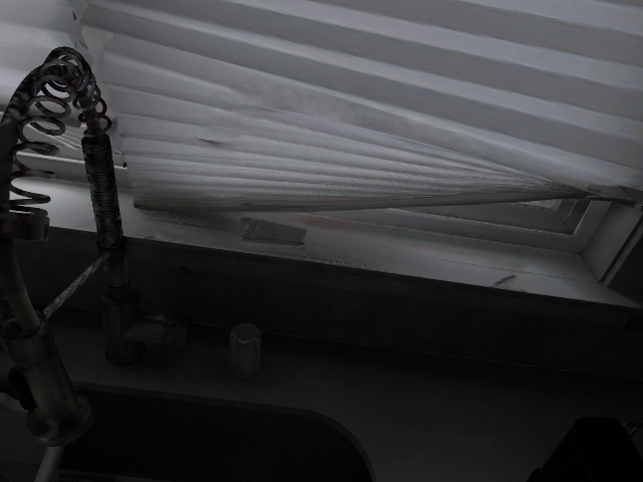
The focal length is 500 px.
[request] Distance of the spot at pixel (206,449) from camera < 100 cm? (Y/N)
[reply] Y.
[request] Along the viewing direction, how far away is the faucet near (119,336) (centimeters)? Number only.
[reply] 64.3
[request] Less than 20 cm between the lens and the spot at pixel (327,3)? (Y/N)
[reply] N.
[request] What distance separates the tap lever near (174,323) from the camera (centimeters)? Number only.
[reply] 65.0
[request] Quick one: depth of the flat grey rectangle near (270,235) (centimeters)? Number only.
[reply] 67.4
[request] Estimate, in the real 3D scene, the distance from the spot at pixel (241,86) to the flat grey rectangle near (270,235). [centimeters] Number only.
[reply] 20.2
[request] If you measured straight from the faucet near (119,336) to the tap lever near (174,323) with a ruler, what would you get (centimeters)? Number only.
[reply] 7.2
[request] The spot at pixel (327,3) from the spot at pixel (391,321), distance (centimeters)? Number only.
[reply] 44.6
